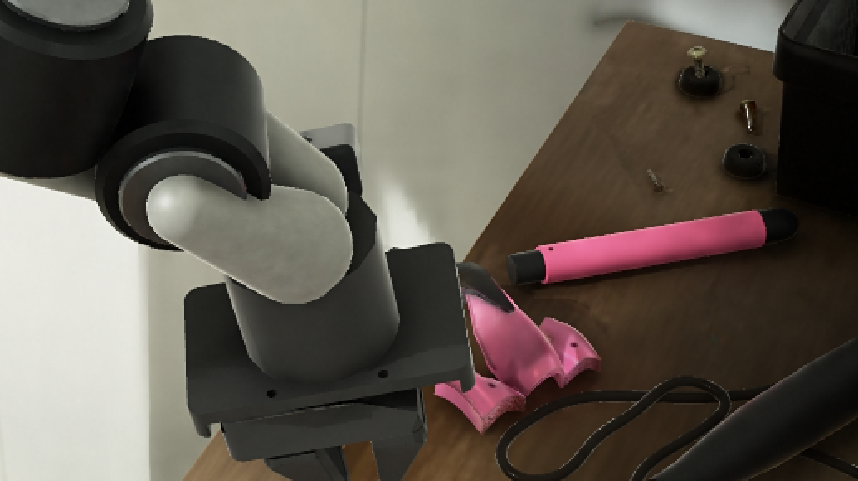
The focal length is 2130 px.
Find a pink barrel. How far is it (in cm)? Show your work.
Position in the image: (608, 252)
Edges: (508, 270), (798, 221)
Size in the image = sqrt((798 - 508)**2 + (270 - 221)**2) = 294 px
True size ~ 15.3 cm
Distance from the camera = focal length * true size / size in the image = 2130 * 15.3 / 294 = 110.8 cm
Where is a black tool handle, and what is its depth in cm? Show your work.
Position in the image: (767, 438)
Edges: (792, 373), (829, 435)
Size in the image = sqrt((829 - 792)**2 + (435 - 373)**2) = 72 px
True size ~ 3.2 cm
Distance from the camera = focal length * true size / size in the image = 2130 * 3.2 / 72 = 94.7 cm
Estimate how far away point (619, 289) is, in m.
1.063
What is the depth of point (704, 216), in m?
1.106
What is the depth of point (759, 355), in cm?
102.1
